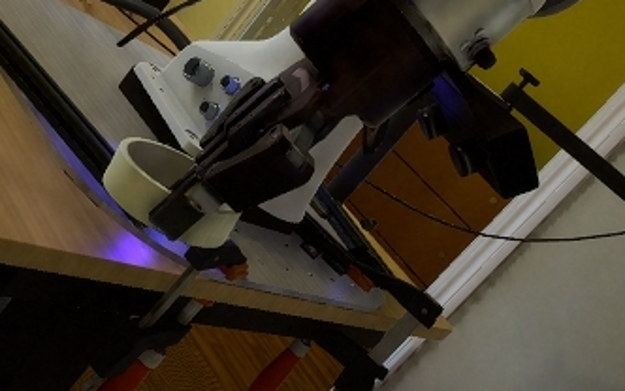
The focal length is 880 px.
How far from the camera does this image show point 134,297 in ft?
2.227

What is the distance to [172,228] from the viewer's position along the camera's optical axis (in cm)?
49.8

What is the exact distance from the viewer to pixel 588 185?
1.535 m

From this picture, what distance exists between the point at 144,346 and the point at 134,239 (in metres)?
0.082

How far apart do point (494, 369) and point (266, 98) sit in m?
1.166

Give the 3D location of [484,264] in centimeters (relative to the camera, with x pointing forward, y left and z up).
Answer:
(159.1, -30.5, -12.2)

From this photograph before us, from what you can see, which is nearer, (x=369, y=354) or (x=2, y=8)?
(x=2, y=8)

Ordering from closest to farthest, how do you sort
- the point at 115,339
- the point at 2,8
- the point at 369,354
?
the point at 115,339
the point at 2,8
the point at 369,354

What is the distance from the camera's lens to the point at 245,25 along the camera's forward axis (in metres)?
2.035

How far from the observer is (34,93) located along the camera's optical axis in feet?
2.260

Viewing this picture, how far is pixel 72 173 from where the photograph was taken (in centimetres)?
63.8

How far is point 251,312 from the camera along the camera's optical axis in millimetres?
802

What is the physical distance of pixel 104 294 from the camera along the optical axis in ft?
2.142

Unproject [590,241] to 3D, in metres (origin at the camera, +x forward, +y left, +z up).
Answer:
(1.513, -0.463, -0.077)

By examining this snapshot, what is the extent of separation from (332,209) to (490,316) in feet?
2.154

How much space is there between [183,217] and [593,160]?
2.663 feet

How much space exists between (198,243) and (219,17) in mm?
1645

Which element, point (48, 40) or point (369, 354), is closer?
point (48, 40)

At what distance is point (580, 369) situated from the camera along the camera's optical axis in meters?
1.476

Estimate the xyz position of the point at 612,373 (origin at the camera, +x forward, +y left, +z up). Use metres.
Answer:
(1.448, -0.479, -0.285)

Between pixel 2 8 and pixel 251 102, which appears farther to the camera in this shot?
pixel 2 8

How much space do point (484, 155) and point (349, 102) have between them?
0.256ft

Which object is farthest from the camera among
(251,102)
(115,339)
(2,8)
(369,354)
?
(369,354)
